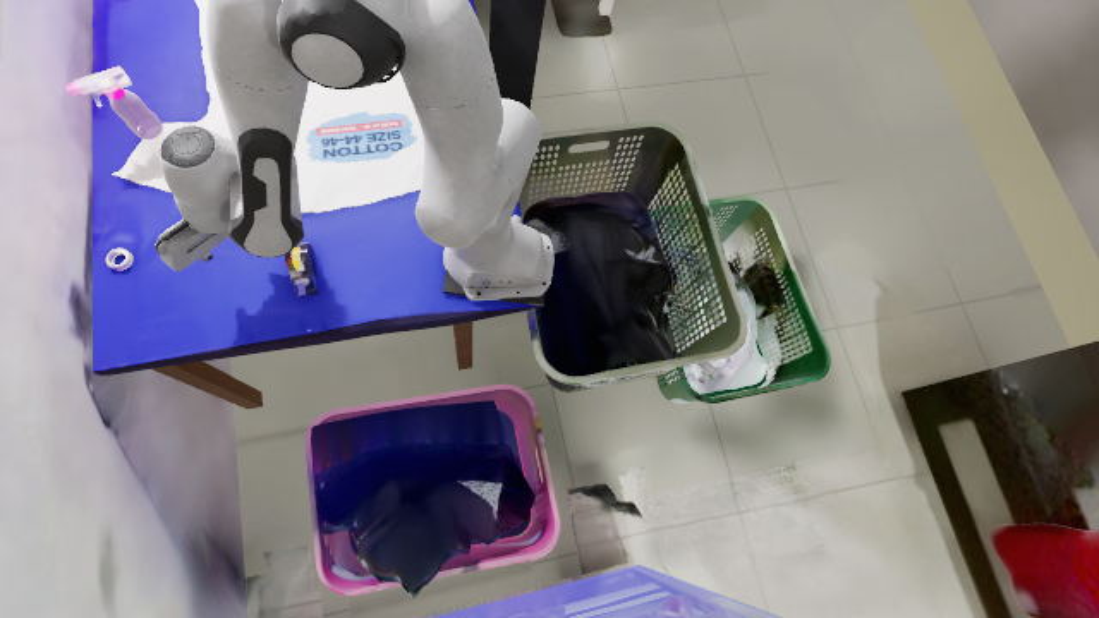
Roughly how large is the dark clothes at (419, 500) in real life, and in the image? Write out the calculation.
Physical size ≈ 50.8 cm
Edge pixels: (317, 517), (528, 482)
Size in the image = √((528 − 317)² + (517 − 482)²) = 214 px
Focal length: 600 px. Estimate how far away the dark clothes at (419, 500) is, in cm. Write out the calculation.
Depth = focal length × physical size / size in the image = 600 × 50.8 / 214 = 142.4 cm
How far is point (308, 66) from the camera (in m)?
0.585
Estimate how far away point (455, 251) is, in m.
1.103
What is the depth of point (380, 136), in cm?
128.7
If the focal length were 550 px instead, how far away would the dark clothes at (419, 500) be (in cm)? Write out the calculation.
Depth = focal length × physical size / size in the image = 550 × 50.8 / 214 = 130.6 cm
